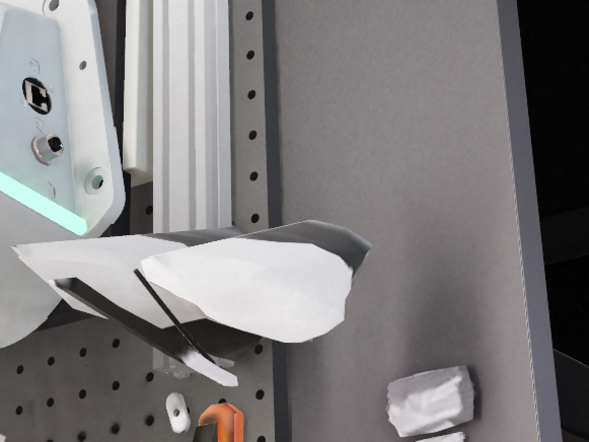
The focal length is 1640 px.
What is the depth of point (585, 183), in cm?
149.0
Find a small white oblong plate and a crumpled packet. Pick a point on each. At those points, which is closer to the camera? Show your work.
Small white oblong plate: pixel (176, 401), depth ~ 90.1 cm
Crumpled packet: pixel (450, 404), depth ~ 80.7 cm
Compare the depths: 80.7 < 90.1
Answer: crumpled packet
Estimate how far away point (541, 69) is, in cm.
155.1
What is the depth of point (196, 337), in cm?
84.3
